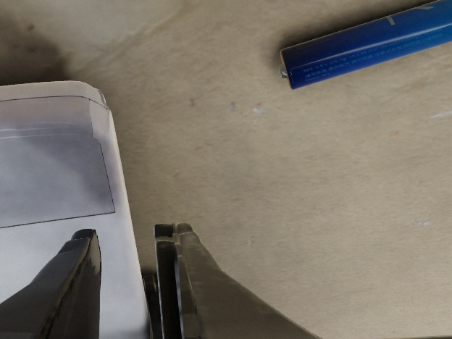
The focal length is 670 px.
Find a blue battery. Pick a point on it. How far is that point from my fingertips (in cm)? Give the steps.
Where the fingertips would meet: at (127, 233), depth ≈ 14.3 cm
Blue battery: at (384, 44), depth ≈ 15.7 cm
Forward = object depth − fingertip depth = 15.7 − 14.3 = 1.4 cm
Right of the fingertips ≈ 6.0 cm
Down from the fingertips ≈ -4.3 cm
Distance = √(forward² + right² + down²) = √(1.4² + 6.0² + (-4.3)²) = 7.5 cm
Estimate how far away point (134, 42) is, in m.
0.159
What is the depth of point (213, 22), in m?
0.158
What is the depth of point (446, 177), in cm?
21.7
